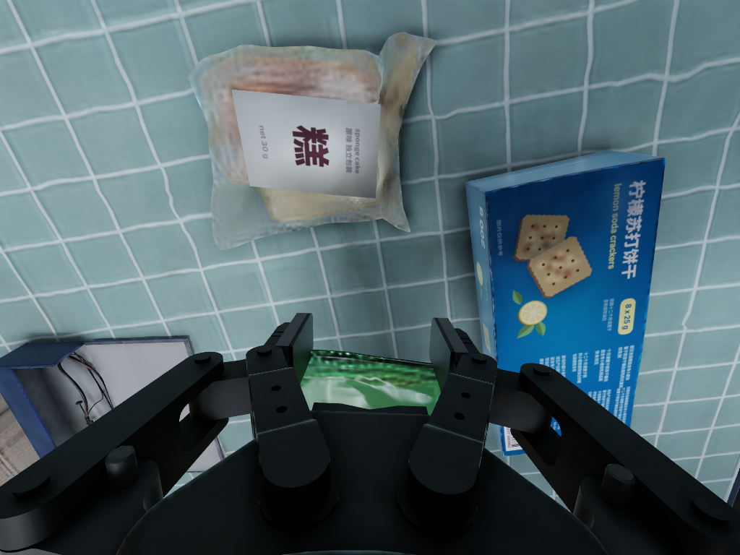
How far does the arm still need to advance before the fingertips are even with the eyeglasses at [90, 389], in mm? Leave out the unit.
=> 98
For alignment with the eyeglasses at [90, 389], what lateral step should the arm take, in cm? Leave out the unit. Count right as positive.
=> -24.2
